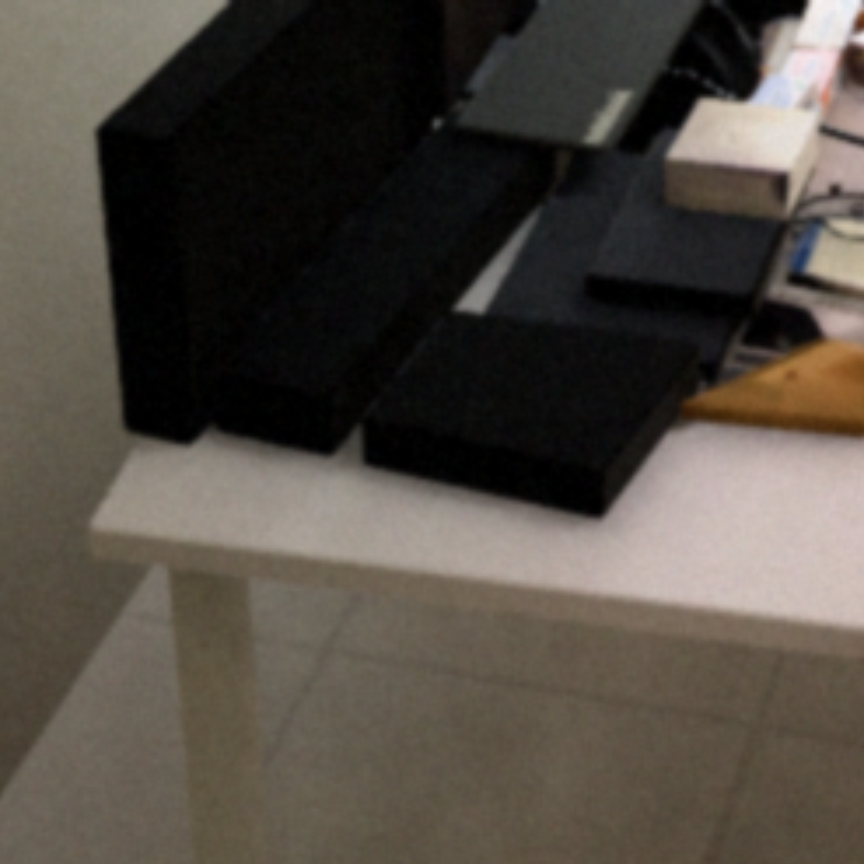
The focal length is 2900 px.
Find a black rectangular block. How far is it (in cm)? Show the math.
Position in the image: (585, 449)
Opposite edges: (395, 375), (664, 435)
Apparent span = √((664 - 395)² + (435 - 375)²) = 276 px
Real span ≈ 15.6 cm
Depth = focal length × real span / apparent span = 2900 × 15.6 / 276 = 163.9 cm
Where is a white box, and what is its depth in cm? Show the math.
Position in the image: (701, 176)
Opposite edges: (671, 150), (814, 167)
Apparent span = √((814 - 671)² + (167 - 150)²) = 144 px
Real span ≈ 9.4 cm
Depth = focal length × real span / apparent span = 2900 × 9.4 / 144 = 189.3 cm
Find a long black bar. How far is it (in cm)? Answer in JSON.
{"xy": [449, 222], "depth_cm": 176.1}
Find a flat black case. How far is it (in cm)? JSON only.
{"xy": [683, 274], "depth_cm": 172.8}
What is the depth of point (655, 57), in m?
1.92
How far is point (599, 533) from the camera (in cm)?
157.4
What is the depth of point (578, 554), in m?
1.56
